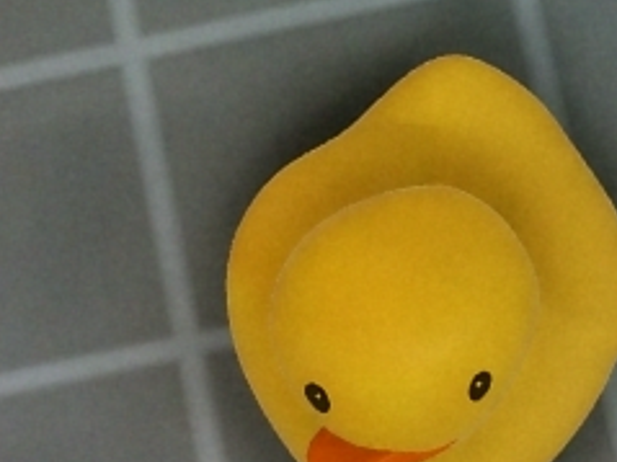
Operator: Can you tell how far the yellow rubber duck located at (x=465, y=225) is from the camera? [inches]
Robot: 19.9 inches
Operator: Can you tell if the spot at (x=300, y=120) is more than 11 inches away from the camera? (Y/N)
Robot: Y
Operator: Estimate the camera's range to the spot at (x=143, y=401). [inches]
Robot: 21.3 inches
